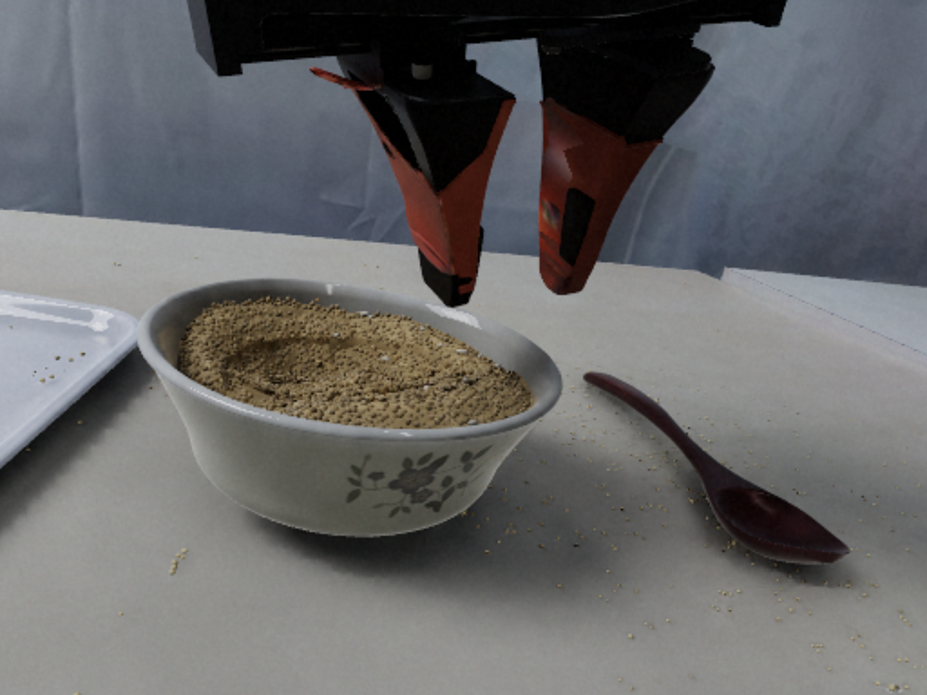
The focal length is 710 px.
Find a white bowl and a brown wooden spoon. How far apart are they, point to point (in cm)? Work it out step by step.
White bowl: at (299, 471), depth ~ 17.7 cm
Brown wooden spoon: at (752, 522), depth ~ 27.0 cm
Difference across the image ~ 15.3 cm
Depth difference = 27.0 - 17.7 = 9.3 cm
Straight-line distance = sqrt(difference across the image**2 + depth difference**2) = sqrt(15.3**2 + 9.3**2) = 17.9 cm
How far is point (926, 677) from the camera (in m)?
0.21
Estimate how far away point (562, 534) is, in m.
0.24
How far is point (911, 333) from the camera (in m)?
0.65
